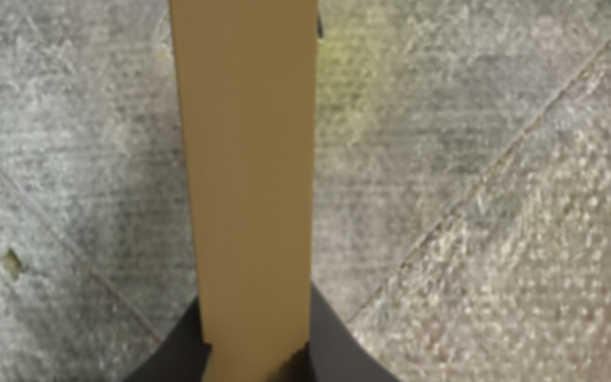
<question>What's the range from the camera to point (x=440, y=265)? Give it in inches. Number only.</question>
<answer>18</answer>
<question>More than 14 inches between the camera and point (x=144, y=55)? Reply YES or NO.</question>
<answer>YES</answer>
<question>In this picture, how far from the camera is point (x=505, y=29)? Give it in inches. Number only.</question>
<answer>20</answer>
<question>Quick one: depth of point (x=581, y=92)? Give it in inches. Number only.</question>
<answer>20</answer>
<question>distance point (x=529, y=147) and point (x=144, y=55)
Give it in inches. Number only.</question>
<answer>12</answer>
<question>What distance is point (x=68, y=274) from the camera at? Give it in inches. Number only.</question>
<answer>18</answer>
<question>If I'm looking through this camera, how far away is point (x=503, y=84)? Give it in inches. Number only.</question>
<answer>20</answer>
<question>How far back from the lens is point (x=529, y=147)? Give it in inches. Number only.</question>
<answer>19</answer>
